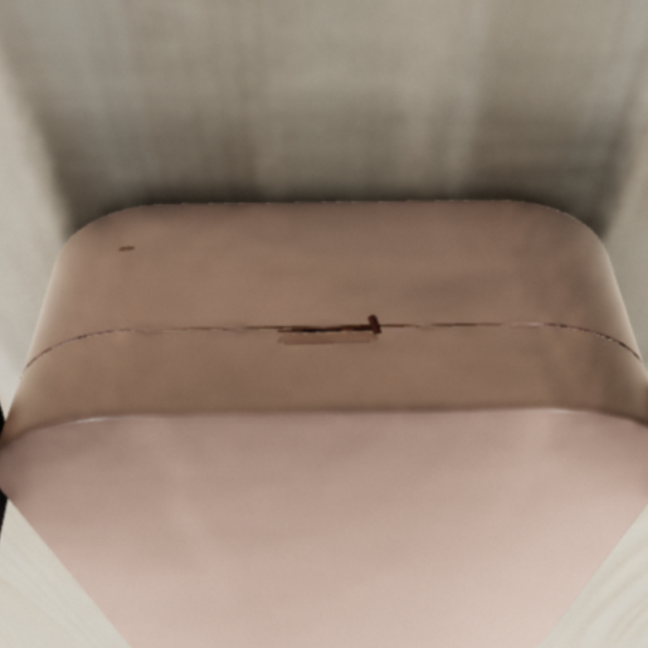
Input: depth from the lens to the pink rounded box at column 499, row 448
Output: 4.1 in
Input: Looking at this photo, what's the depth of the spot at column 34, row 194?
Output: 4.6 in
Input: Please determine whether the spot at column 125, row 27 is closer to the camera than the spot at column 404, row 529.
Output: yes
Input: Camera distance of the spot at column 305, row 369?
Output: 3.9 in
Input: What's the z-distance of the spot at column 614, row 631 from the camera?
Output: 12.2 in
